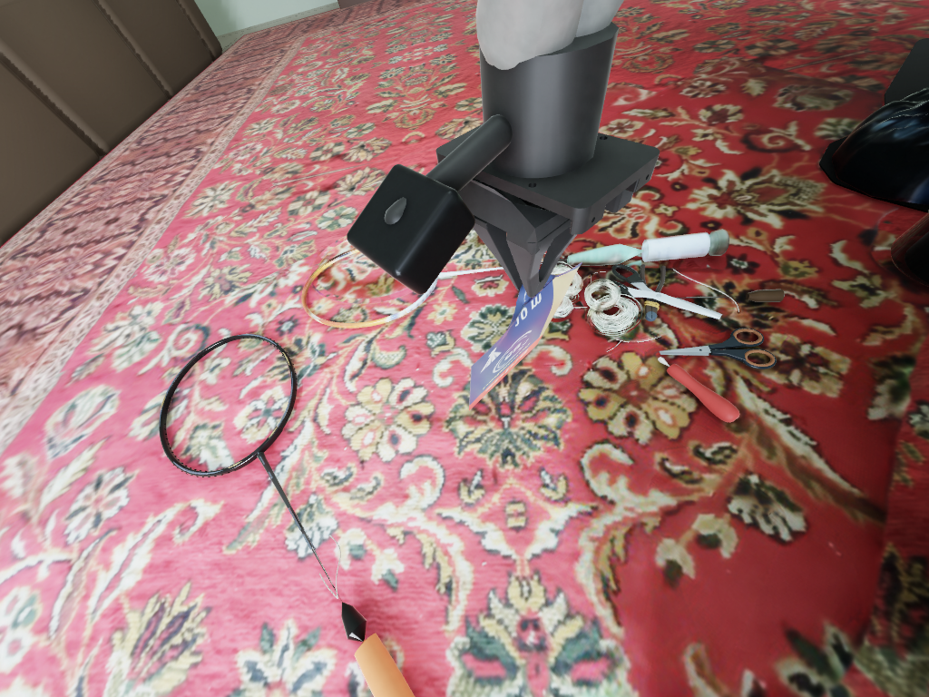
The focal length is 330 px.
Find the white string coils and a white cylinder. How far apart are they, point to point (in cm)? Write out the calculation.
White string coils: at (595, 311), depth ≈ 44.0 cm
White cylinder: at (698, 240), depth ≈ 44.3 cm
Offset in the image plane ≈ 17.1 cm
Depth offset = 44.3 − 44.0 = 0.3 cm
Total distance = √(offset in the image plane² + depth offset²) = √(17.1² + 0.3²) = 17.1 cm
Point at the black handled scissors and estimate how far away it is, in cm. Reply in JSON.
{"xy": [674, 302], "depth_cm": 41.9}
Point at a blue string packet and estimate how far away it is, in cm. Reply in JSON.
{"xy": [507, 357], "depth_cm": 32.3}
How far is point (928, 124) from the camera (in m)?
0.43
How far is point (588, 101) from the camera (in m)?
0.14
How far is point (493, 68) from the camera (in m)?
0.13
